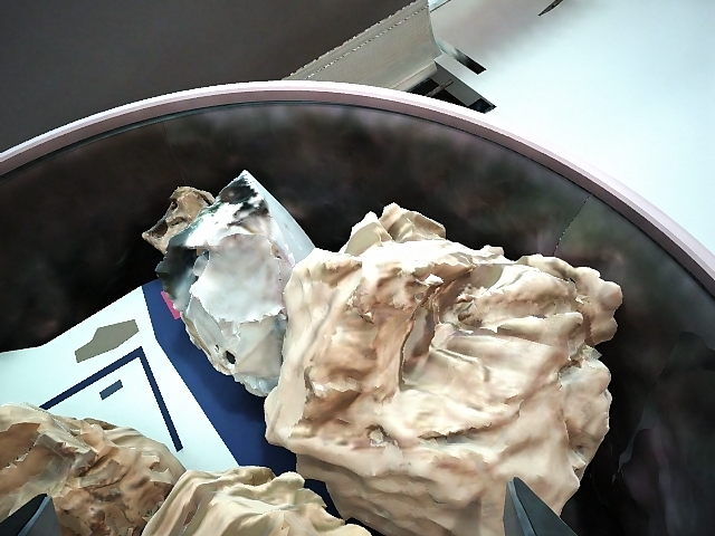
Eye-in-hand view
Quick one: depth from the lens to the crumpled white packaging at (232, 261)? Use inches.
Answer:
The camera is 5.6 inches from the crumpled white packaging at (232, 261).
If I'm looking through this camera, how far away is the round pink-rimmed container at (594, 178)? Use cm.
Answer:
13.8 centimetres.
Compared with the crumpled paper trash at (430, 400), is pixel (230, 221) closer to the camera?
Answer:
nope
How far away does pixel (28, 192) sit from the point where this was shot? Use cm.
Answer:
Maybe 17.5 centimetres.
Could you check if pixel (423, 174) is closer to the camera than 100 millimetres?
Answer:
nope
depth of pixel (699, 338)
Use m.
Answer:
0.118 metres.
